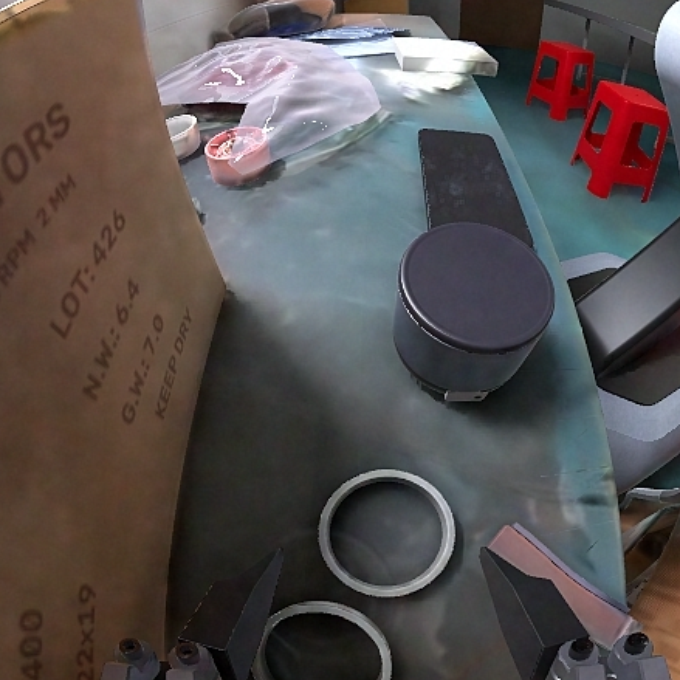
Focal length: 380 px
Operator: What is the full left/right, up/down, forward/back move of the jaws toward the clear plastic bag at (x=285, y=101) in cm?
Robot: 7.6 centimeters left, 26.0 centimeters up, 14.2 centimeters forward
Operator: what correction lines the end effector up with the point at (x=465, y=188)? horizontal and vertical
Use cm.
Robot: 6.6 centimeters right, 18.5 centimeters up
Operator: Where is the point at (x=412, y=479) left-right relative to the gripper fingers, and how far in cm?
Robot: 1.4 centimeters right
Operator: tcp to the point at (x=465, y=188) along the approach axis, how far
Use cm.
Robot: around 15.0 centimeters
Operator: what's the side-to-side gap from the fingers to the grey ring at (x=448, y=527)
Use cm.
Robot: 2.8 centimeters right
Operator: Is the gripper going to be short of the grey ring at (x=448, y=527) even after moving 4 centimeters in the direction it points?
Robot: no
